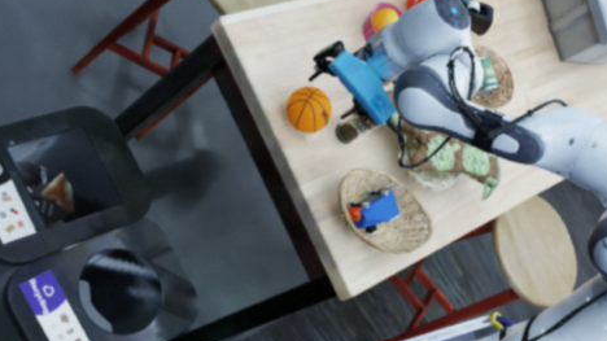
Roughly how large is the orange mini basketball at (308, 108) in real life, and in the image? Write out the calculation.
Actual size ≈ 8.7 cm
Opposite edges: (308, 86), (308, 133)
Size in the image = 133 - 86 = 47 px
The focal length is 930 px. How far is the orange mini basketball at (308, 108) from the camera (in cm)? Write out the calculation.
Depth = focal length × actual size / size in the image = 930 × 8.7 / 47 = 172.1 cm
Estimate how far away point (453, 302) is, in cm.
343.4
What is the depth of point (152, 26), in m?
2.69
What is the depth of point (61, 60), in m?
2.70
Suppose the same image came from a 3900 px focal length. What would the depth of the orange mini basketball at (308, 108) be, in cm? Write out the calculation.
Depth = focal length × actual size / size in the image = 3900 × 8.7 / 47 = 721.9 cm
